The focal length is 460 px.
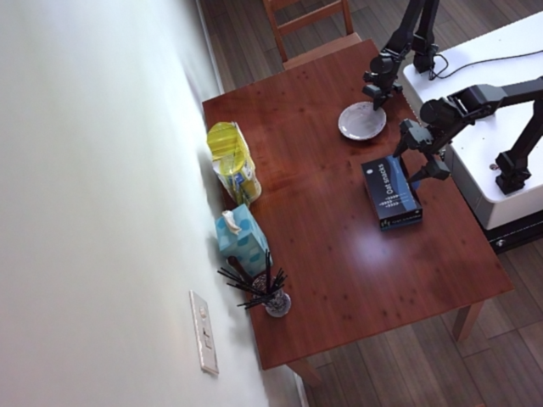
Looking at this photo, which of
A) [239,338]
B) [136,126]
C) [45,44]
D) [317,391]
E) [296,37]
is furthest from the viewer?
[296,37]

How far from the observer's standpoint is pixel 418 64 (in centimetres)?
178.4

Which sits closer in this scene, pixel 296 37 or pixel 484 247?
pixel 484 247

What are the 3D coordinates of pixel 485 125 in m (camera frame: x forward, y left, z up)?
(1.629, -0.759, 0.278)

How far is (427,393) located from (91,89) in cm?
176.8

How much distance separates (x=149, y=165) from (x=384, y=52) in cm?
97.4

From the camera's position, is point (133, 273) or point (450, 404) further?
point (450, 404)

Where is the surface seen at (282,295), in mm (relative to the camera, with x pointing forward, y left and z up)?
(1410, -35, -282)

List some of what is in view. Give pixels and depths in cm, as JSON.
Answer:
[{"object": "blue tissue box", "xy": [245, 233], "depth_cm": 136.2}, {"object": "white bowl", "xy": [357, 118], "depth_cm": 178.0}]

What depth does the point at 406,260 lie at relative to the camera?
1.466 metres

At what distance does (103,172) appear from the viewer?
81.0 centimetres

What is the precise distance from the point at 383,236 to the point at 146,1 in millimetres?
1202

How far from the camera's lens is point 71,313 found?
1.889 ft

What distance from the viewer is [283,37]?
10.570 ft

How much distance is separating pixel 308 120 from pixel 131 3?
767mm

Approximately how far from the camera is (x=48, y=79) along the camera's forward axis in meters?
0.732

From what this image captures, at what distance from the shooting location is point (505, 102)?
1.088 meters

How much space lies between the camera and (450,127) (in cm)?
111.3
